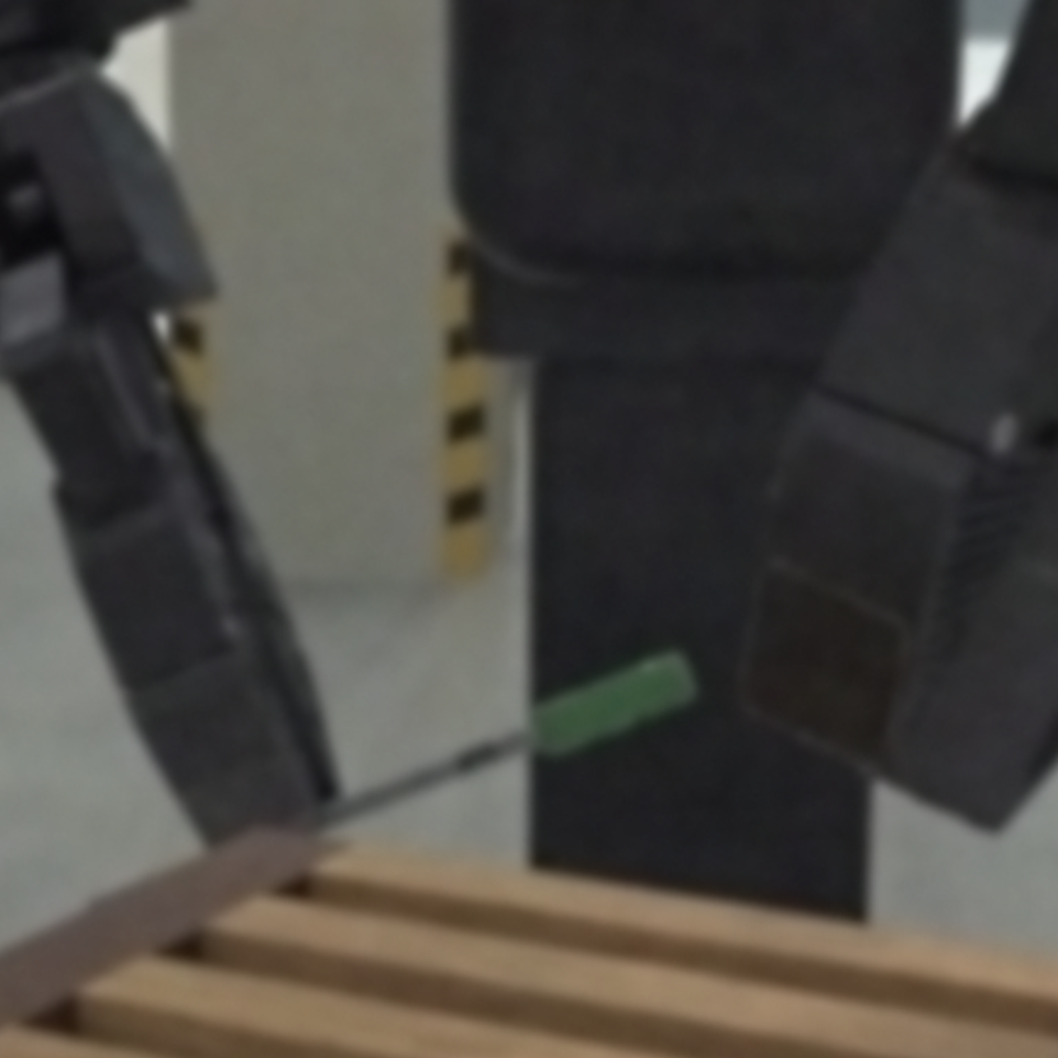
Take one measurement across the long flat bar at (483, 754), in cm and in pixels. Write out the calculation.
Actual span ≈ 8.4 cm
Opposite edges: (325, 817), (688, 674)
Apparent span = sqrt((688 - 325)^2 + (817 - 674)^2) = 390 px
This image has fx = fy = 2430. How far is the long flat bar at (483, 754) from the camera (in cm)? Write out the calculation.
Depth = focal length * actual span / apparent span = 2430 * 8.4 / 390 = 52.3 cm
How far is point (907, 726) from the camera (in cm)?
32.0
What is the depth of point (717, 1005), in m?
0.329
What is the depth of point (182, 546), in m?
0.505
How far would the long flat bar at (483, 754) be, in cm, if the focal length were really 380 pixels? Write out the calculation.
Depth = focal length * actual span / apparent span = 380 * 8.4 / 390 = 8.2 cm
